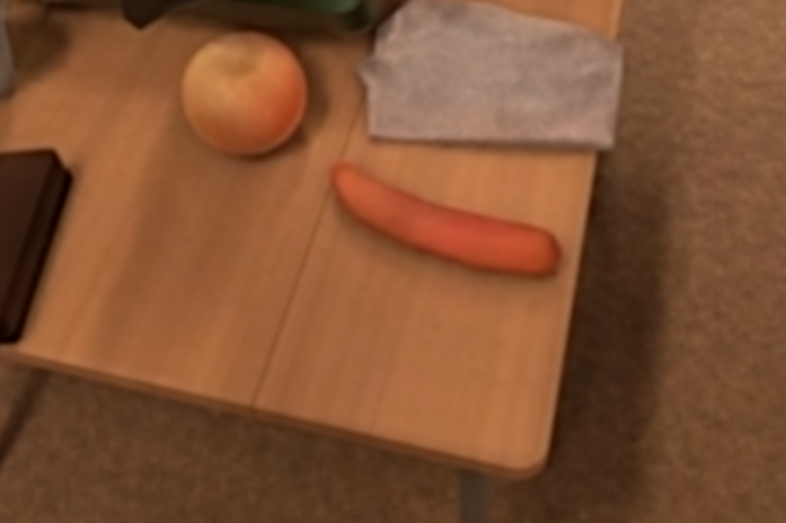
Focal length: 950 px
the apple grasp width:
6.8 cm
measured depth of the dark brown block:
51.3 cm
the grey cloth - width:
15.6 cm
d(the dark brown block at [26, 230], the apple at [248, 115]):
13.4 cm
